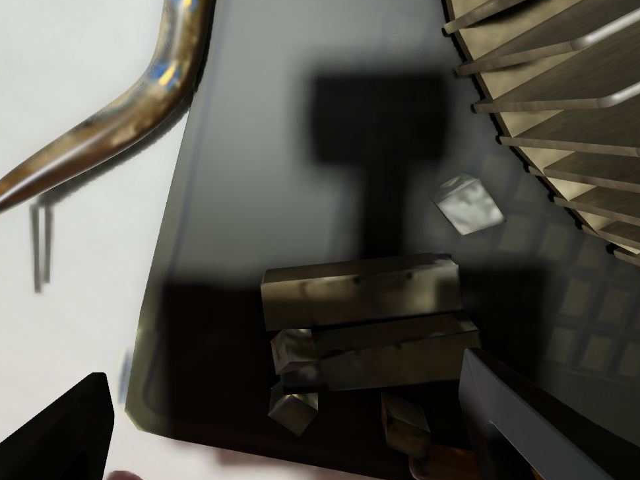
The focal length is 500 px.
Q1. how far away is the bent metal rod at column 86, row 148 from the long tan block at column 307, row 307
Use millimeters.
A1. 86mm

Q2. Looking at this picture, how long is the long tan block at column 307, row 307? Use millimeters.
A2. 66mm

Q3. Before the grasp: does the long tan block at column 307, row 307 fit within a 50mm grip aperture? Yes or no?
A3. yes

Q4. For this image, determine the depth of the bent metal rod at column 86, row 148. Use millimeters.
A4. 148mm

